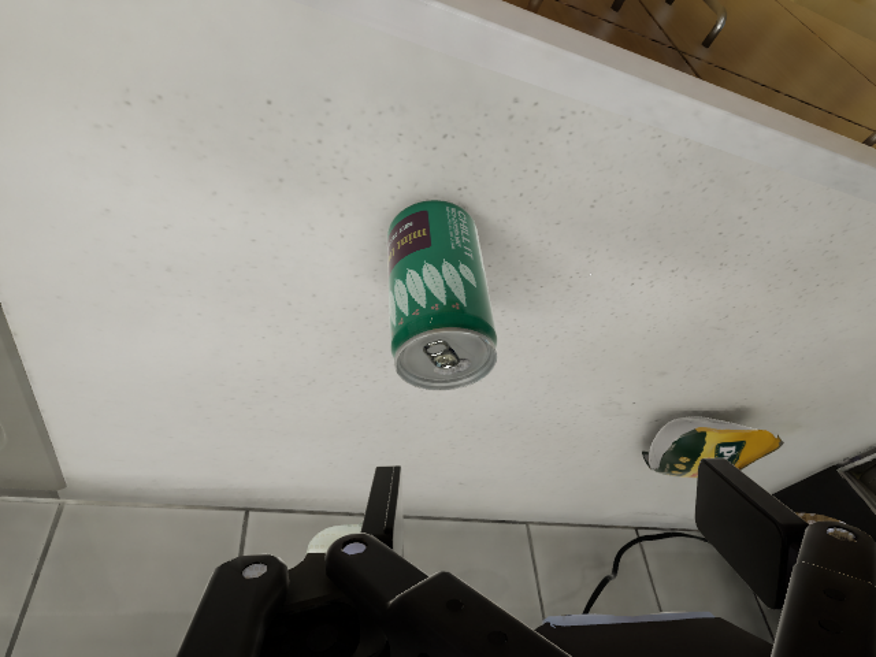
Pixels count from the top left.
Prompt: For the gripper to line up with the point at (316,268), what vertical move in the end effector's frame is needed, in inches? No need to be exact.
Response: 2 inches up

Prompt: Determine whether the gripper is lined up with the green soda can at (422,318) to a tolerance of 0.9 inches. (Y/N)
Response: N

Prompt: To grab the point at (316,268), do I steer left or right?
Response: left

Prompt: Relative to the gripper, how far over to the left or right is the point at (34,377), in inches? No need to be exact.
Response: 14 inches left

Prompt: If the end effector travels 9 inches straight along where it's pointed, does it stop short of the green soda can at (422,318)? (Y/N)
Response: N

Prompt: How far is the point at (34,377) from me, looking through this camera, in inches? No need to be exact.
Response: 17 inches

Prompt: How far do the arm's fingertips sit from the point at (497,256), in inches? No need to be exact.
Response: 9 inches

Prompt: Tool tip moves 7 inches along its heading. Still short of the point at (316,268) afterwards? (Y/N)
Response: Y

